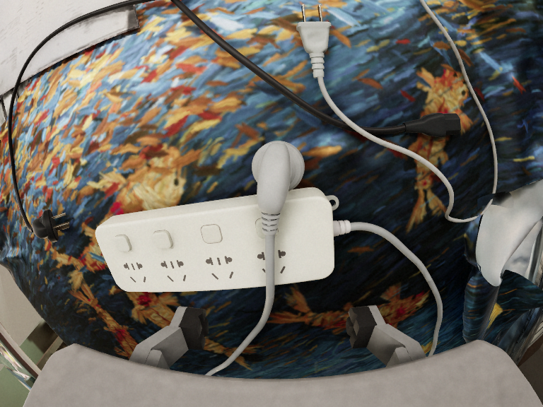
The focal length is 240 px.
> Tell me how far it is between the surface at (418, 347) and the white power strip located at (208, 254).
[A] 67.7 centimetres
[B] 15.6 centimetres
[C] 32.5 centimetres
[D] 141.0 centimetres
[B]
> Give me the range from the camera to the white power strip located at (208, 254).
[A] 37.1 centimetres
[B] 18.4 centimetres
[B]
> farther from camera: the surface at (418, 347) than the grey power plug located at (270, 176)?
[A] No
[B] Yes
[A]
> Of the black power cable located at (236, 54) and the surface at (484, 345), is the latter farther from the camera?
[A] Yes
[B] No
[B]
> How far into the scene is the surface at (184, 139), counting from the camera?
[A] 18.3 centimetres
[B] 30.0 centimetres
[A]
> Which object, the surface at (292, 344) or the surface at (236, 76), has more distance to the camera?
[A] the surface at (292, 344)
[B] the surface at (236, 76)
[A]
